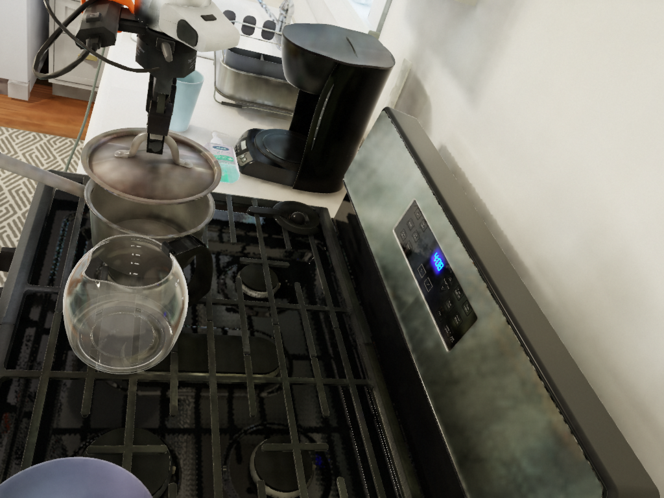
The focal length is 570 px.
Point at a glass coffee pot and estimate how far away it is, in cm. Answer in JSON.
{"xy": [120, 331], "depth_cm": 67.3}
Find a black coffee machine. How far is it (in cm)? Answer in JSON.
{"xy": [308, 155], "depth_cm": 122.1}
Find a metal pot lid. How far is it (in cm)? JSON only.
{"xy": [113, 170], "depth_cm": 79.0}
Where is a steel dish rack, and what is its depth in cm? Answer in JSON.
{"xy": [273, 92], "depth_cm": 142.9}
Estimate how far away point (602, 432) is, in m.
0.56
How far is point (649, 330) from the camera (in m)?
0.63
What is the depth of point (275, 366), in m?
0.87
